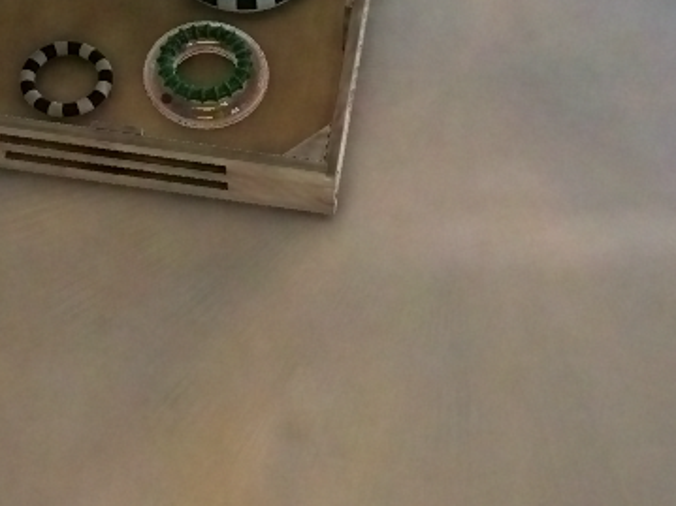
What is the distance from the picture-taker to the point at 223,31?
2.871 feet

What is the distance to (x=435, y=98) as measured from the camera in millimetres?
897

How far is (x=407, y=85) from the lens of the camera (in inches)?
35.50

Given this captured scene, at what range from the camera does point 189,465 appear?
0.770 m

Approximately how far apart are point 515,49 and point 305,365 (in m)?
0.292

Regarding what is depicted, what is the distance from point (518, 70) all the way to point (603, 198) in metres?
0.119

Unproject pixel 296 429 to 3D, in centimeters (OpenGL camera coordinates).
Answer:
(-2.5, -10.8, -78.2)

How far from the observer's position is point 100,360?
2.623ft

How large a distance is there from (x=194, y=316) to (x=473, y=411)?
18.6cm

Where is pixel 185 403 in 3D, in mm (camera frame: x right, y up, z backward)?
(-92, -92, -788)

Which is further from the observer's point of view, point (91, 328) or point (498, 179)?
point (498, 179)

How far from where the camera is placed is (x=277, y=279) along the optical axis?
828 millimetres

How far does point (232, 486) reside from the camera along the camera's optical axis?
76.5 cm

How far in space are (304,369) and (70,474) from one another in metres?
0.150

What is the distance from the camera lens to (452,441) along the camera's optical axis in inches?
30.76

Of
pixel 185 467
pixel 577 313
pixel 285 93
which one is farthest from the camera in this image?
pixel 285 93
